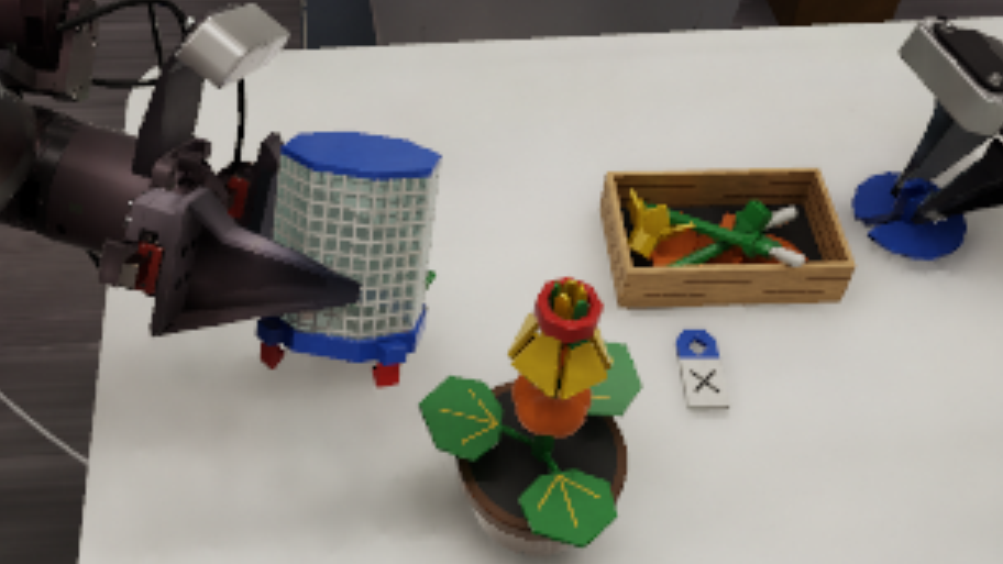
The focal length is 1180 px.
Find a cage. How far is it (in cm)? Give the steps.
Pixel: (331, 212)
Opposite edges: (336, 359), (368, 132)
Apparent span = √((368 - 336)² + (359 - 132)²) = 229 px
Actual span ≈ 10.6 cm
Distance = focal length · actual span / apparent span = 1180 · 10.6 / 229 = 54.6 cm
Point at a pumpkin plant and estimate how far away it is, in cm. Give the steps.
Pixel: (555, 499)
Opposite edges: (469, 497), (636, 370)
Apparent span = √((636 - 469)² + (497 - 370)²) = 210 px
Actual span ≈ 10.4 cm
Distance = focal length · actual span / apparent span = 1180 · 10.4 / 210 = 58.4 cm
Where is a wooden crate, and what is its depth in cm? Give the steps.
Pixel: (691, 285)
Opposite edges: (604, 240), (844, 233)
Apparent span = √((844 - 604)² + (240 - 233)²) = 240 px
Actual span ≈ 14.5 cm
Distance = focal length · actual span / apparent span = 1180 · 14.5 / 240 = 71.3 cm
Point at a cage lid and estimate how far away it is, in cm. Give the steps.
Pixel: (918, 245)
Opposite edges: (853, 198), (962, 234)
Apparent span = √((962 - 853)² + (234 - 198)²) = 115 px
Actual span ≈ 7.0 cm
Distance = focal length · actual span / apparent span = 1180 · 7.0 / 115 = 71.8 cm
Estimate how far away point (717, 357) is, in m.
0.69
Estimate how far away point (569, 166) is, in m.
0.79
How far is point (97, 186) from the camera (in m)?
0.52
